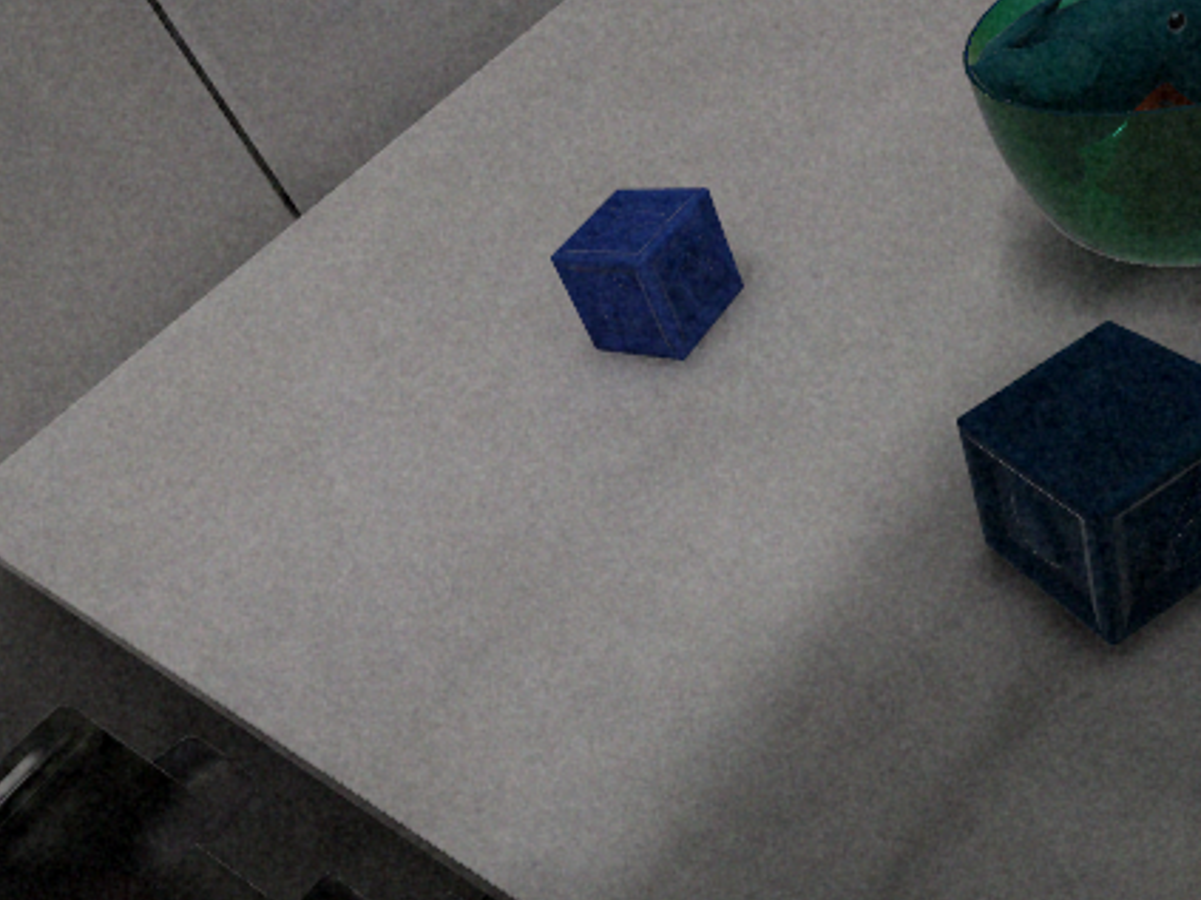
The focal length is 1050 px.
Operator: From this vantage point, how far off is the dark blue cube at (1108, 484), in m? Round it. Just the number.
Robot: 0.26
Operator: From this vantage point, how far off is the blue cube at (665, 273), in m? Round it. Just the number.
Robot: 0.44
Operator: From this photo, how wide is the blue cube at (665, 273), in m? Round it. Just the number.
Robot: 0.07
Operator: Distance, the dark blue cube at (1108, 484) to the blue cube at (665, 273), in m? Round it. Just the number.
Robot: 0.23
